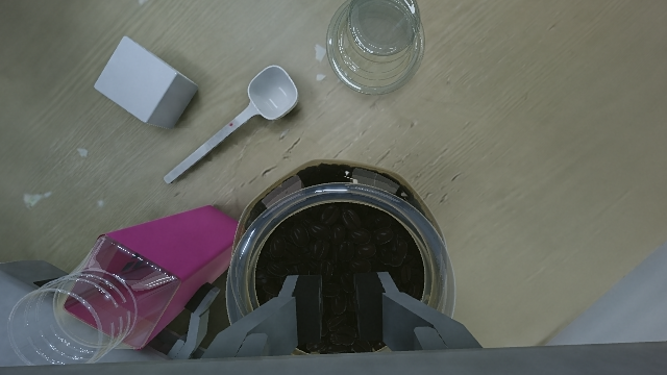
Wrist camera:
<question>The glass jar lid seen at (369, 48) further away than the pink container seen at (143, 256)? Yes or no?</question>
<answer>Yes</answer>
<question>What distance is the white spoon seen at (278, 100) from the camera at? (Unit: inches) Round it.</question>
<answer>8 inches</answer>
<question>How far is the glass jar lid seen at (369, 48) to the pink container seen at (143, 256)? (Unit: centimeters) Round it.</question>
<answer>22 centimeters</answer>
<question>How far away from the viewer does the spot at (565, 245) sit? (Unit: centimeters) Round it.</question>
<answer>22 centimeters</answer>
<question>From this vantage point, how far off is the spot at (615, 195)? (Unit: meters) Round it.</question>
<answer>0.22 meters</answer>
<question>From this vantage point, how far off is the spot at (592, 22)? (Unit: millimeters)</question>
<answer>204 millimeters</answer>
